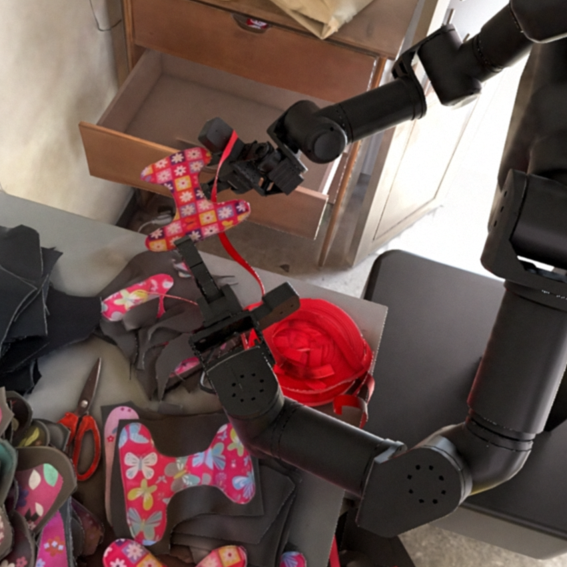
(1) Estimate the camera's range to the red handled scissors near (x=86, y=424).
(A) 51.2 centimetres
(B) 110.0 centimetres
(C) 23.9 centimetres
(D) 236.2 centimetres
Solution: B
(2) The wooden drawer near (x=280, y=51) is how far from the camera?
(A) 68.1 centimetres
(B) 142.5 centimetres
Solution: B
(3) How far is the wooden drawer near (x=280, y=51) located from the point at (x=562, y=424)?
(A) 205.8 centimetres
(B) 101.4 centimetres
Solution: B
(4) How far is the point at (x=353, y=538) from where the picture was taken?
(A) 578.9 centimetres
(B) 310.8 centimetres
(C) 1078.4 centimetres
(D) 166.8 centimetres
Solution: D
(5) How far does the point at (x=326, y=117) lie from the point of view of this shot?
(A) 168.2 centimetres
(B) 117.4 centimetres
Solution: B
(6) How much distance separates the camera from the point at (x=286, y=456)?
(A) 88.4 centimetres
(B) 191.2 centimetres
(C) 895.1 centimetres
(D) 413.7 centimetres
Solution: A
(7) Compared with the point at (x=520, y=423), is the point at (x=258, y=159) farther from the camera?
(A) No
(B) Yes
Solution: B
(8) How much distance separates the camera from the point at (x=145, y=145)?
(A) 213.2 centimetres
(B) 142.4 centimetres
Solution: B
